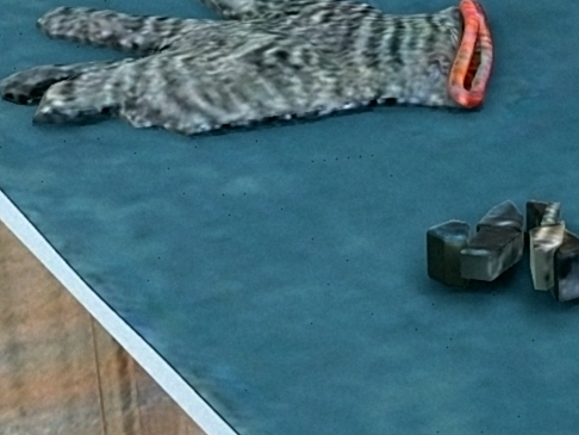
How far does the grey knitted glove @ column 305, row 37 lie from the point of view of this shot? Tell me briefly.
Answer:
About 147 centimeters from the camera.
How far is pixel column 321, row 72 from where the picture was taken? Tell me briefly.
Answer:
It's roughly 145 centimeters from the lens.
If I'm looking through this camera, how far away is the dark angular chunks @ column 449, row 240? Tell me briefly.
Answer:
Maybe 132 centimeters.
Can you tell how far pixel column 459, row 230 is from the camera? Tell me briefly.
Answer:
133 centimeters from the camera.
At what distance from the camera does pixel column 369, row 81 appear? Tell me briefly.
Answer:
Looks like 144 centimeters.
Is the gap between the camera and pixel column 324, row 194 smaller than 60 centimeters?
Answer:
No.
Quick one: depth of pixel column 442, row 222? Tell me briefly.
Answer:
About 137 centimeters.
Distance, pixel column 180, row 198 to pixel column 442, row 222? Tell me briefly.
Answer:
I'd say 10 centimeters.
